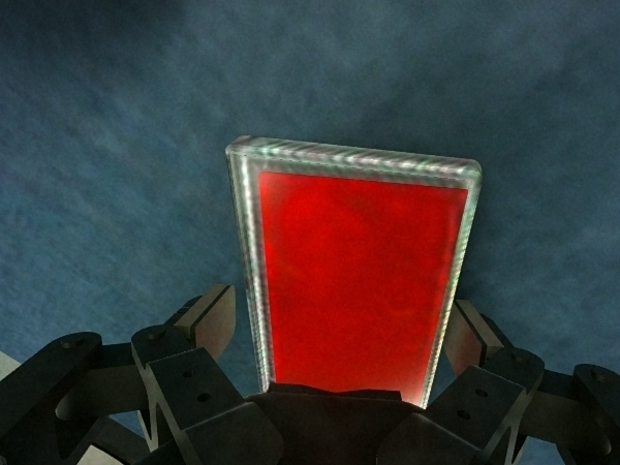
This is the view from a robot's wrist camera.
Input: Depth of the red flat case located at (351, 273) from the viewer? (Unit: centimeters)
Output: 13.3 cm.
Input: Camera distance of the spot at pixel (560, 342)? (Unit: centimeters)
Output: 13.6 cm.
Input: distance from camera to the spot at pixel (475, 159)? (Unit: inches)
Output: 4.5 in.
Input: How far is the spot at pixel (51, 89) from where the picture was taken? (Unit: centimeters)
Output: 14.5 cm.
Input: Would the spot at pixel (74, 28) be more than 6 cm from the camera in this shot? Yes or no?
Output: Yes.
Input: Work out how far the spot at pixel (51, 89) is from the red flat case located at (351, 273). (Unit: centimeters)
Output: 13.1 cm.
